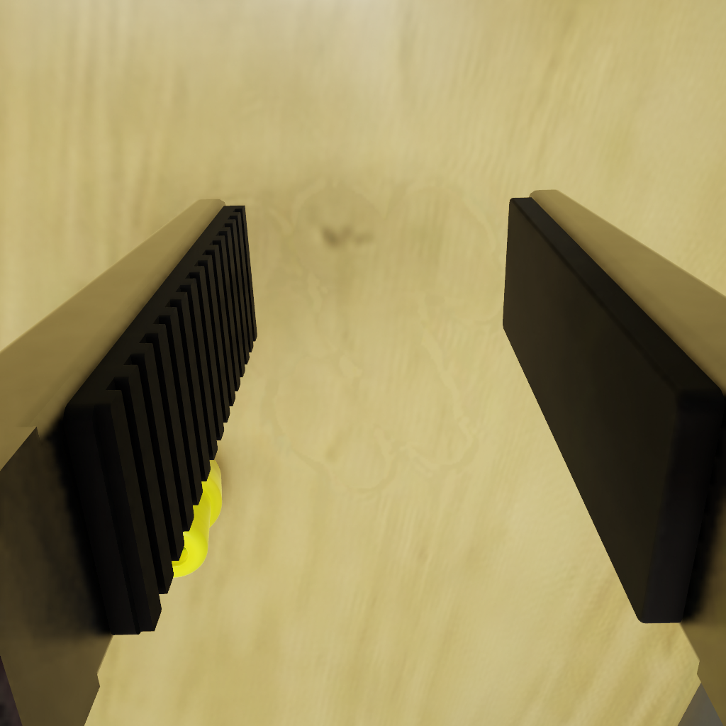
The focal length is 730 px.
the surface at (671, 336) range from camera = 6 cm
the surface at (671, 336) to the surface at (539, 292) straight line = 3 cm
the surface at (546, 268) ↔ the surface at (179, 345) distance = 4 cm
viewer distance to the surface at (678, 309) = 6 cm
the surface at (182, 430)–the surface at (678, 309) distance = 5 cm
